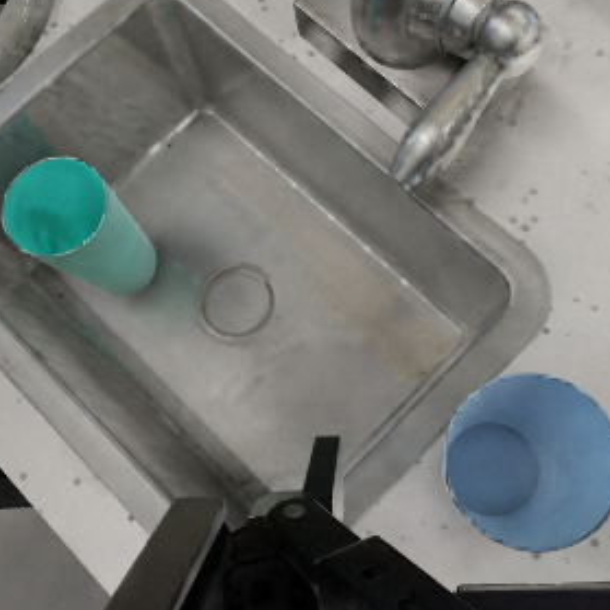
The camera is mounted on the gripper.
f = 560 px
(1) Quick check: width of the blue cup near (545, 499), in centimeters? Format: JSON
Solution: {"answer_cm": 4.8}
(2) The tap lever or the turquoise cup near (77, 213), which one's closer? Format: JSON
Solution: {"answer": "tap lever"}
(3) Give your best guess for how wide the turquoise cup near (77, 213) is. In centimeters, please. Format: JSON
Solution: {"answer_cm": 4.6}
